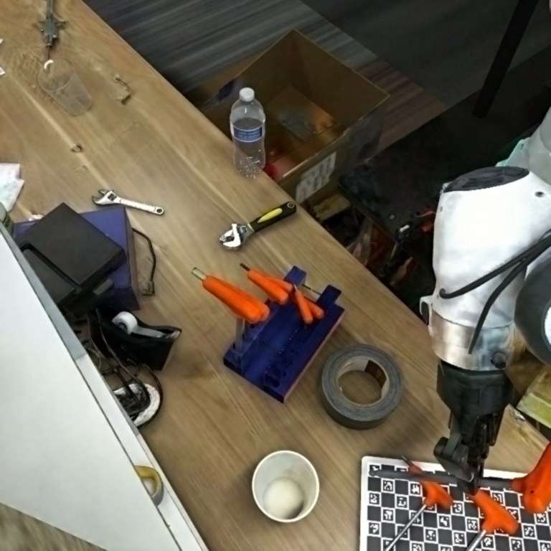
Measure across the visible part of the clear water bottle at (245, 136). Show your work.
Real size ~ 6.3 cm
Opposite edges: (231, 136), (264, 136)
Apparent size = 264 - 231 = 33 px
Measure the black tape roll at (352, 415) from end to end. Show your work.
Real size ~ 13.6 cm
Opposite edges: (341, 425), (379, 348)
Apparent size = sqrt((379 - 341)**2 + (425 - 348)**2) = 86 px
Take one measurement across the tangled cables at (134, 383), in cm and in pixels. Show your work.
Real size ~ 16.2 cm
Opposite edges: (99, 330), (155, 415)
Apparent size = sqrt((155 - 99)**2 + (415 - 330)**2) = 102 px
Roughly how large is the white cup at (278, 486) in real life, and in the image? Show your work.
Real size ~ 8.8 cm
Opposite edges: (252, 486), (319, 486)
Apparent size = 319 - 252 = 67 px
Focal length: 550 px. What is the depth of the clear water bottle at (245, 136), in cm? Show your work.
Distance = focal length * real size / apparent size = 550 * 6.3 / 33 = 105.0 cm
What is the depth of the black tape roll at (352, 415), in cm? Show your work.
Distance = focal length * real size / apparent size = 550 * 13.6 / 86 = 87.0 cm
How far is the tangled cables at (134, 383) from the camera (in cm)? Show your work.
Distance = focal length * real size / apparent size = 550 * 16.2 / 102 = 87.4 cm
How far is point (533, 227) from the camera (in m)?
0.46
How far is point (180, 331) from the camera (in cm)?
88.7
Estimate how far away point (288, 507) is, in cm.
79.5
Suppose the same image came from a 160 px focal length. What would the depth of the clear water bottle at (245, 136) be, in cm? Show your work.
Distance = focal length * real size / apparent size = 160 * 6.3 / 33 = 30.5 cm
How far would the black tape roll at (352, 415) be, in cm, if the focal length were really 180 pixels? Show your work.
Distance = focal length * real size / apparent size = 180 * 13.6 / 86 = 28.5 cm
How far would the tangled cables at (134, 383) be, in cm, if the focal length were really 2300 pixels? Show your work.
Distance = focal length * real size / apparent size = 2300 * 16.2 / 102 = 365.3 cm
